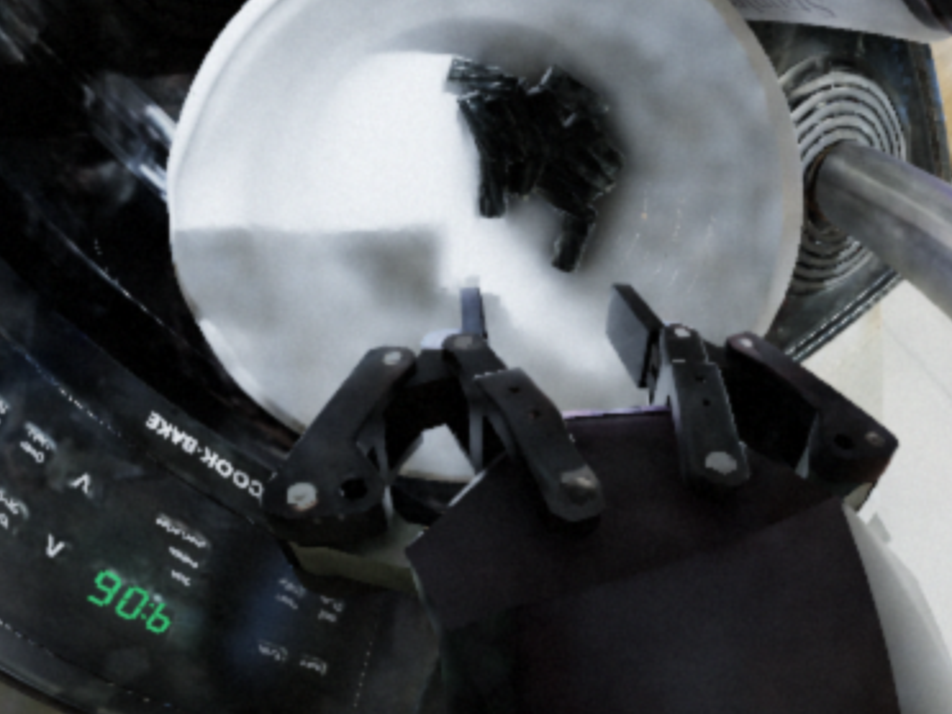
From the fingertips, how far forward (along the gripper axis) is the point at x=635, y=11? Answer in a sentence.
Moving straight along its axis, the tool tip reaches the level of the point at x=635, y=11 after 5 centimeters.
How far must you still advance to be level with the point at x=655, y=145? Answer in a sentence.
Along the tool axis, the point at x=655, y=145 sits beyond the tool tip by 10 centimeters.
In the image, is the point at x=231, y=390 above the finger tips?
No.
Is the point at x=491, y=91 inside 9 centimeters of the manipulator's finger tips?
no
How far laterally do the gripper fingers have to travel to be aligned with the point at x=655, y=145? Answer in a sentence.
The left/right displacement of the point at x=655, y=145 relative to the tool tip is 8 centimeters right.
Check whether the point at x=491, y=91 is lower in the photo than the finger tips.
No.
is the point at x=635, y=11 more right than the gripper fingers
yes
